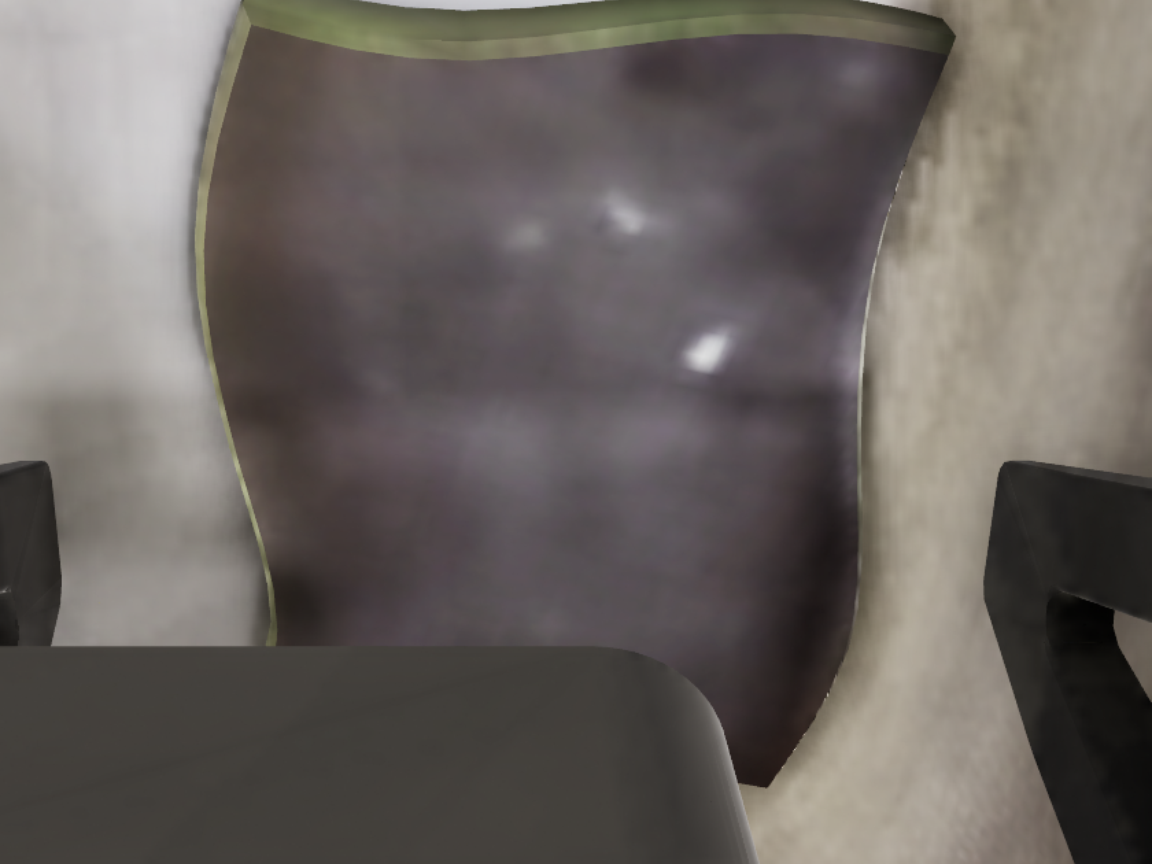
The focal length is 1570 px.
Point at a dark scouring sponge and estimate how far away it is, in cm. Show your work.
Position in the image: (671, 316)
Edges: (197, 288), (860, 402)
Size in pixels = sqrt((860 - 197)^2 + (402 - 288)^2) = 673 px
Physical size: about 7.2 cm
Distance from the camera = focal length * physical size / size in pixels = 1570 * 7.2 / 673 = 16.8 cm
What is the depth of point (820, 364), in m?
0.17
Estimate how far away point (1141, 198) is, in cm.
15.2
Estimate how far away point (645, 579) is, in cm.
18.4
